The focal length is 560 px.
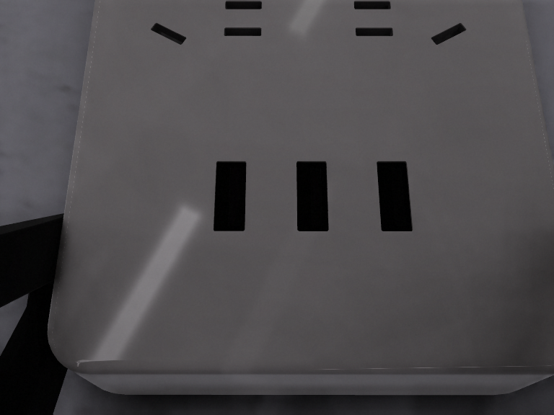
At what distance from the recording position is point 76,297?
89 mm

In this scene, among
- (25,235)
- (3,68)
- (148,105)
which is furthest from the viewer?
(3,68)

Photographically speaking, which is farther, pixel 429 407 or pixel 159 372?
pixel 429 407

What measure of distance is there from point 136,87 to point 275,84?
2.5 centimetres

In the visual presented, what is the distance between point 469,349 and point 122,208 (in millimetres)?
60

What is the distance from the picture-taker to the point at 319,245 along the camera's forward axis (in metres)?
0.09

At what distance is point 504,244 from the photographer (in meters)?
0.09

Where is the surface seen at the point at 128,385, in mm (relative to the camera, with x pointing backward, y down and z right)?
(-95, 30, -25)

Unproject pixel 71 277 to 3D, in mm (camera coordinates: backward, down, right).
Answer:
(-90, 11, -33)

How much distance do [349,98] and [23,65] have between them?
0.08 m

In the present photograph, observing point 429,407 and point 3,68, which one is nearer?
point 429,407

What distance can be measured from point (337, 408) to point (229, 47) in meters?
0.07

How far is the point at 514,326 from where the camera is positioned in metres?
0.09

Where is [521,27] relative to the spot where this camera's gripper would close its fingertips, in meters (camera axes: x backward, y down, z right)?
(0.000, -0.041, 0.041)

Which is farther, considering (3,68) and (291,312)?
(3,68)

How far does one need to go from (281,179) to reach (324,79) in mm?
22

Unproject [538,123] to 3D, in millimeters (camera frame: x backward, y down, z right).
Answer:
(-100, -15, 47)

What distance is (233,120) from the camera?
3.94 inches

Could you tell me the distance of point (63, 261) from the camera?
3.58 inches

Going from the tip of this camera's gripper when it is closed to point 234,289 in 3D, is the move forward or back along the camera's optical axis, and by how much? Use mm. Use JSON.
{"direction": "back", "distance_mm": 18}

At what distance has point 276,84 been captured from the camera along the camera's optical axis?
0.337ft

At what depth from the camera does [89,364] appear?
0.09 meters

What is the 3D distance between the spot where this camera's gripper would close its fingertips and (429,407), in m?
0.04

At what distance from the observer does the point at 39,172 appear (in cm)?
12.7

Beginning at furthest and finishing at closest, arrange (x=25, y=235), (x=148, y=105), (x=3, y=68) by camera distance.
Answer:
(x=3, y=68), (x=148, y=105), (x=25, y=235)

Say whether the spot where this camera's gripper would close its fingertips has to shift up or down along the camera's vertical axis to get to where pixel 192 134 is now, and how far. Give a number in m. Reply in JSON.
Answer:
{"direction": "up", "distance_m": 0.020}
